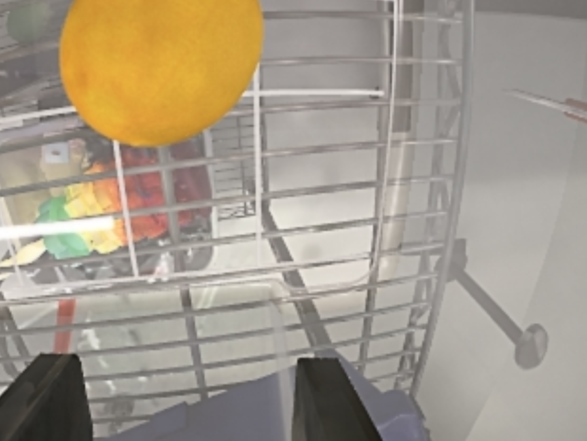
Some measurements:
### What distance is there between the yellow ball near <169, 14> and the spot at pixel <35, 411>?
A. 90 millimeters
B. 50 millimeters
A.

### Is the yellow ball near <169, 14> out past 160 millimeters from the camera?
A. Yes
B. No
B.

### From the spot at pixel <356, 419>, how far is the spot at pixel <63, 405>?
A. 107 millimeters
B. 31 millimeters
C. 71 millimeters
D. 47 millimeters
D.

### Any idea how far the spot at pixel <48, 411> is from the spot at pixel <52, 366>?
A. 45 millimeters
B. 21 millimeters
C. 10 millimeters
C.

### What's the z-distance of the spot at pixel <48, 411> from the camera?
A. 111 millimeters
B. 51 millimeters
B.

